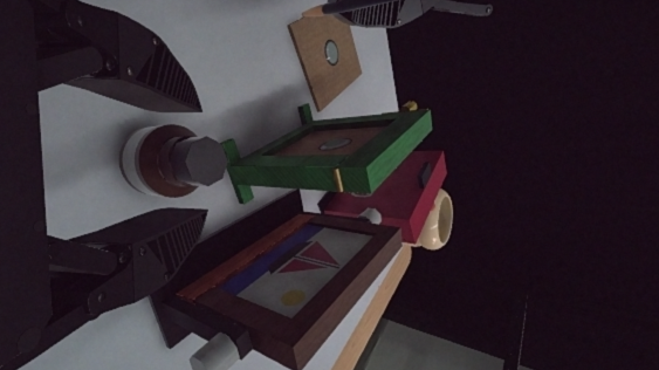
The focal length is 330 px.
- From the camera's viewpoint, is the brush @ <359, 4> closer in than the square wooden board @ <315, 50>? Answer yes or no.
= Yes
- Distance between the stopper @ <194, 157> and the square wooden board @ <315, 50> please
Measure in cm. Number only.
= 25.4
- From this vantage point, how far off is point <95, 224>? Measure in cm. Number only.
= 21.3
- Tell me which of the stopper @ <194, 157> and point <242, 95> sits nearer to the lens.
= stopper @ <194, 157>
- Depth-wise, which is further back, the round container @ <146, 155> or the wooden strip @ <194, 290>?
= wooden strip
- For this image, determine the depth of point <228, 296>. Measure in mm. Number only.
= 234
